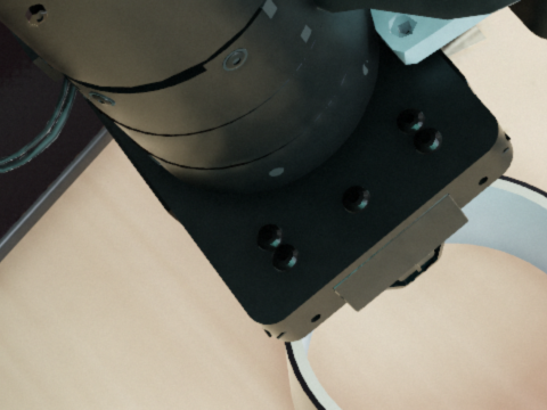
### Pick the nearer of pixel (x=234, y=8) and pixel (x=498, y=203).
pixel (x=234, y=8)

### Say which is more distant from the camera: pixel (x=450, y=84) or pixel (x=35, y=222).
pixel (x=35, y=222)

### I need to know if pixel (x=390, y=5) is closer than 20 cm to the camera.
no

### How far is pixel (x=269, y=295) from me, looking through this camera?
36.7 cm

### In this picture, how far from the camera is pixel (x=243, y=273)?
37.1 cm

